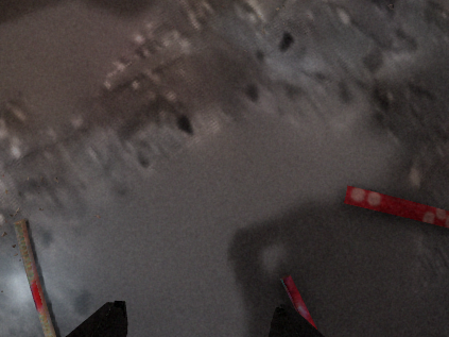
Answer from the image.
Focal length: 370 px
Input: left or right of the gripper, the loose stick at [41, 315]?
Output: Left, I think.
Input: side-to-side offset of the point at [180, 304] from fingertips
Output: Estimate: 0.9 cm left.
Input: Give the along-axis distance from the fingertip plane to the loose stick at [41, 315].
Output: 4.2 cm in the pointing direction.
Input: Along the approach direction, how far is the point at [180, 304] past the fingertips?
Output: 5.0 cm in the pointing direction.
